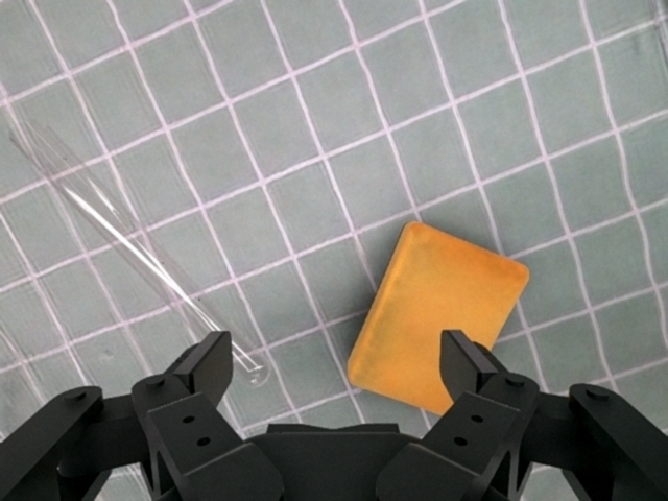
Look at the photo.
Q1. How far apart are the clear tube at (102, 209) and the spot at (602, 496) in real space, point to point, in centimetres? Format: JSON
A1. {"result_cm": 23}

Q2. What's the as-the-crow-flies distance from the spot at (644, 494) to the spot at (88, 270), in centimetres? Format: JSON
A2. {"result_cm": 26}

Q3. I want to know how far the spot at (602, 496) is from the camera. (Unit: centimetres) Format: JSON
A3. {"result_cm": 8}

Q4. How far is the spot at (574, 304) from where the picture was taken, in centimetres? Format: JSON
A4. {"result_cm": 21}

